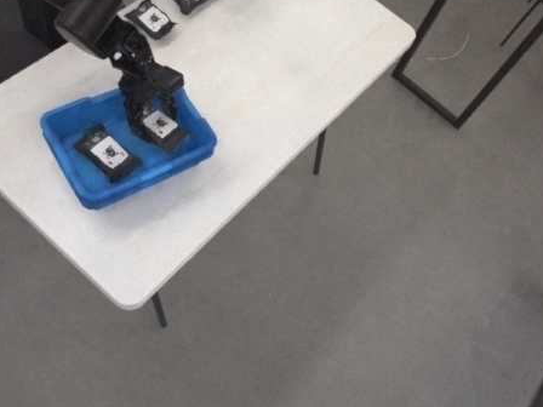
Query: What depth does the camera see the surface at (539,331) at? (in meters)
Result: 2.17
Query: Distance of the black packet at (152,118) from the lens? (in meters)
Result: 1.25
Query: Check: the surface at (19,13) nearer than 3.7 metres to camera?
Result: Yes
